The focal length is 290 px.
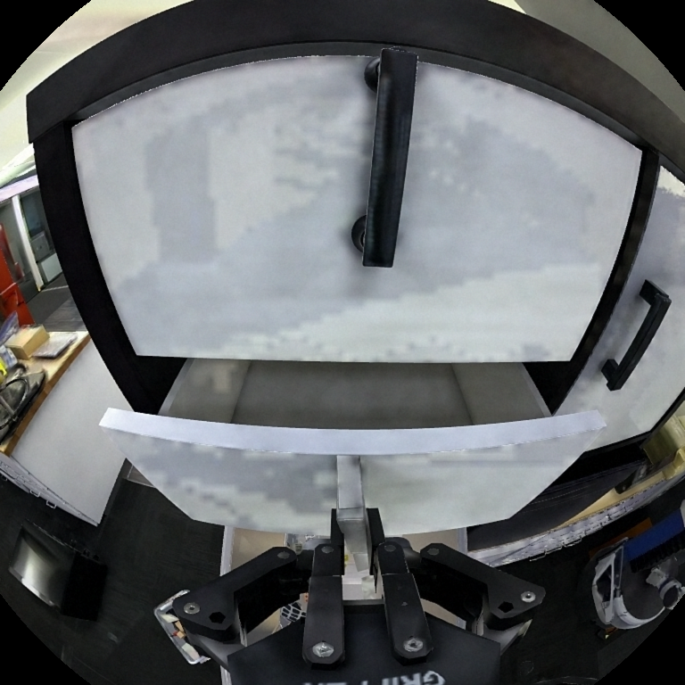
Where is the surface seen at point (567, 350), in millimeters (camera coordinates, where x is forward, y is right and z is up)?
(173, 168, -6)

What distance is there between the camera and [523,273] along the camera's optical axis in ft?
0.46

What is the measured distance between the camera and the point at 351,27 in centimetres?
6.6

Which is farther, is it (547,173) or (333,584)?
(547,173)

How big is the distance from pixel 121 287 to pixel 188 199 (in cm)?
7.7

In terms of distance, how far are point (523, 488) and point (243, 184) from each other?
270mm

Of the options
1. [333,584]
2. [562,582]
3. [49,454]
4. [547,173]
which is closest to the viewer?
[333,584]

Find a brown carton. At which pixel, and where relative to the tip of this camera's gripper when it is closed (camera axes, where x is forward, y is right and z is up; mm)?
[24,349], offset (764, -1743, 69)

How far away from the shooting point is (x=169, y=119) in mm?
91

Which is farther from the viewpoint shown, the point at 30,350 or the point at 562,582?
the point at 30,350

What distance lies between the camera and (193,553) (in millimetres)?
1099

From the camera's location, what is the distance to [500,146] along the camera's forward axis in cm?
9.9

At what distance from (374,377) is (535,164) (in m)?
0.31

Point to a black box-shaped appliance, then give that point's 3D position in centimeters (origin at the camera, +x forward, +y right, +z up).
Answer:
(99,568), at (82.2, -129.0, -120.0)

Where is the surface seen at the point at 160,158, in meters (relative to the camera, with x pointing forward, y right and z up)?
(0.102, -0.088, 0.088)

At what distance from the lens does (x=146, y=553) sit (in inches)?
40.72

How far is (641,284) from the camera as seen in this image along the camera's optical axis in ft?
0.43

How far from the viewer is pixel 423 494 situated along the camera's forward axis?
16.7 cm

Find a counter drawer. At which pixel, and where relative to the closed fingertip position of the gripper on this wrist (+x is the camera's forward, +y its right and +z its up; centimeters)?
[607, 513], offset (41.6, 87.7, -46.4)

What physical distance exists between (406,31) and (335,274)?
12.1 centimetres

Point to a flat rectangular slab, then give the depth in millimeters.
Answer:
(52, 347), 1024 millimeters
